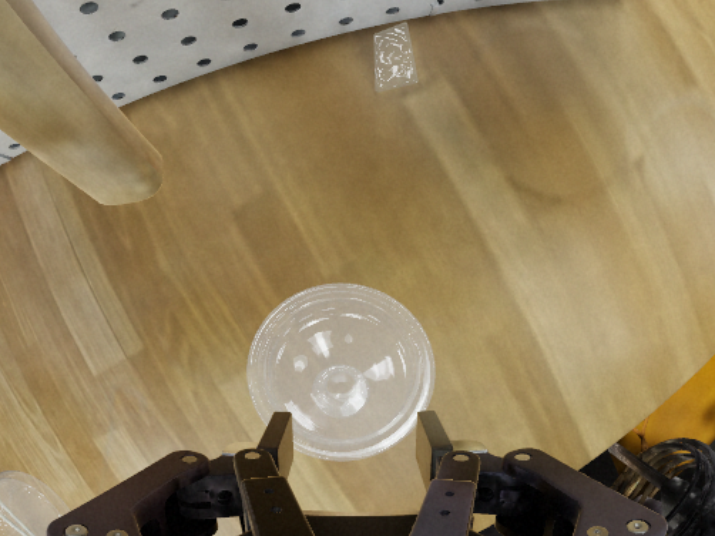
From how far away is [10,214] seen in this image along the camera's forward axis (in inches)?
8.54

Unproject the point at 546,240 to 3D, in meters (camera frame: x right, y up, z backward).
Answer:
(0.102, 0.014, -0.229)

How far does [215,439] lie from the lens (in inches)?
8.99

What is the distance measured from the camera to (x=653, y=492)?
0.38 metres

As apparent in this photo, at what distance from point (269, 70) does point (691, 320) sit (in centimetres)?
30.0

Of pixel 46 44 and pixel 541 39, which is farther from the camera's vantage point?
pixel 541 39

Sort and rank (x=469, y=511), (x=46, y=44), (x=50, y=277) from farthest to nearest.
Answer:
(x=50, y=277) > (x=469, y=511) > (x=46, y=44)

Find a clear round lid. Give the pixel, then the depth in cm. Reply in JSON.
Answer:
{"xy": [359, 378], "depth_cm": 19.4}

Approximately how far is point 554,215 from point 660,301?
0.307 ft

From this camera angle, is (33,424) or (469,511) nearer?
(469,511)

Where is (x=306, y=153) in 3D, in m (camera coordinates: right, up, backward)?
(-0.026, 0.058, -0.222)

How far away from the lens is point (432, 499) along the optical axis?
0.10m

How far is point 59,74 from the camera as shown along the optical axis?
0.07 m

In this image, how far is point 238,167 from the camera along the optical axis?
0.726 feet

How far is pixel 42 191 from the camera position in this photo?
21.7 cm

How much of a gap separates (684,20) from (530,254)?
0.22m

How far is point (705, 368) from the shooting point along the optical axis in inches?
40.12

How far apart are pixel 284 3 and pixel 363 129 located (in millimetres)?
76
